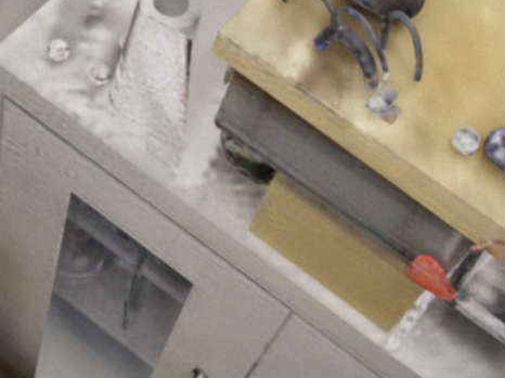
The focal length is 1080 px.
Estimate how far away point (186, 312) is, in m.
1.395
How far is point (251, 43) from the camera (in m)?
0.984
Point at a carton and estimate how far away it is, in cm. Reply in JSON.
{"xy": [310, 229], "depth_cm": 112.3}
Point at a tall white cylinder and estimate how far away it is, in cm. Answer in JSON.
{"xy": [149, 54], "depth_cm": 111.9}
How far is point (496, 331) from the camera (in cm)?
118.9
